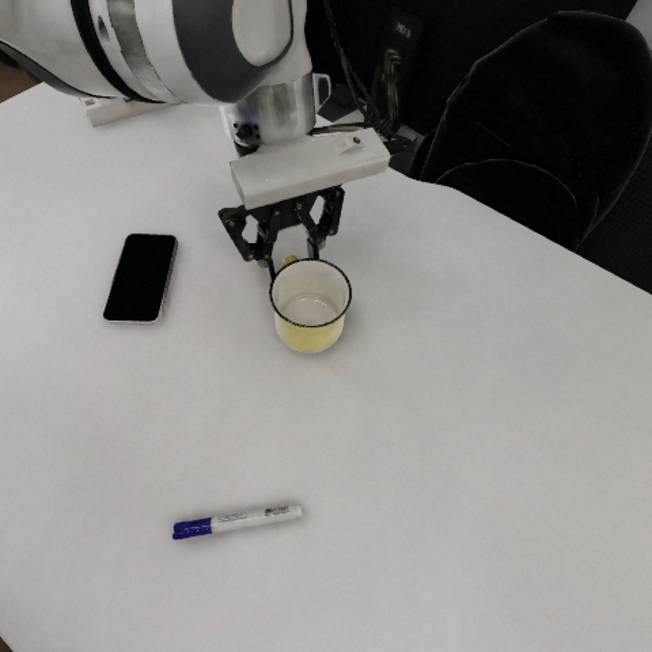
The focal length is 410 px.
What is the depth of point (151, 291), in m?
0.555
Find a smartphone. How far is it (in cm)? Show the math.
Position in the image: (144, 256)
Edge pixels: (114, 273), (169, 286)
Apparent size = √((169 − 114)² + (286 − 273)²) = 57 px
Physical size ≈ 7.9 cm
Depth = focal length × physical size / apparent size = 410 × 7.9 / 57 = 56.8 cm
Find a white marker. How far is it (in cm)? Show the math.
Position in the image: (294, 510)
Edge pixels: (210, 525), (301, 510)
Apparent size = √((301 − 210)² + (525 − 510)²) = 92 px
Physical size ≈ 9.3 cm
Depth = focal length × physical size / apparent size = 410 × 9.3 / 92 = 41.4 cm
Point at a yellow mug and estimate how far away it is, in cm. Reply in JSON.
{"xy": [306, 310], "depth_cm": 56.0}
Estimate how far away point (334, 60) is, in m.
1.029
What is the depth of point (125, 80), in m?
0.271
